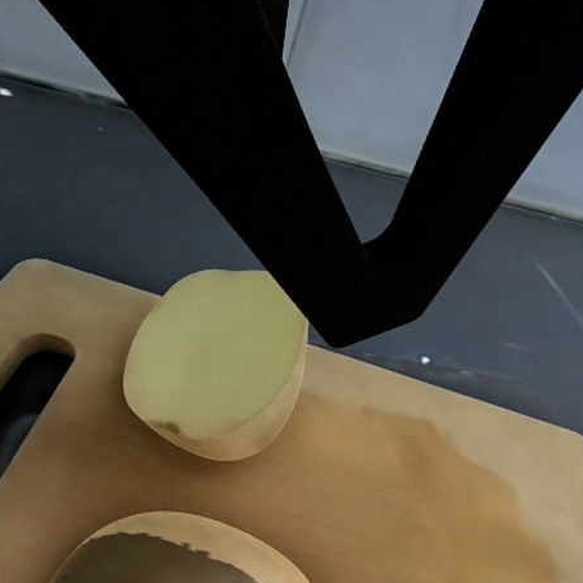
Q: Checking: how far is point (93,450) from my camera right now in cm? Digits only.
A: 10.0
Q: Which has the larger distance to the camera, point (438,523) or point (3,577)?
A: point (438,523)
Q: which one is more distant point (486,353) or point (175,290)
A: point (486,353)
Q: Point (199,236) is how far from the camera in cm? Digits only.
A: 23.3
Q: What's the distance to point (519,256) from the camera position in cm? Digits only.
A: 35.6
